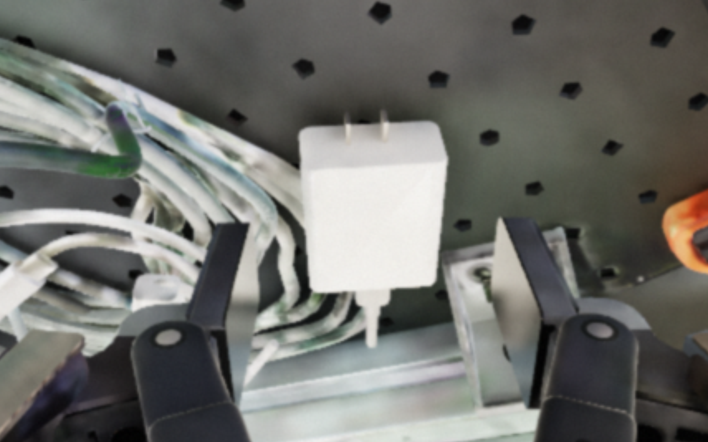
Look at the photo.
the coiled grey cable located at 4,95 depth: 17 cm
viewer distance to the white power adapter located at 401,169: 18 cm
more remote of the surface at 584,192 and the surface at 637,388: The surface at 584,192
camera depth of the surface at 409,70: 19 cm
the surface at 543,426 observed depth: 9 cm
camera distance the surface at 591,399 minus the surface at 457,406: -14 cm
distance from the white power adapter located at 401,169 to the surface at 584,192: 7 cm
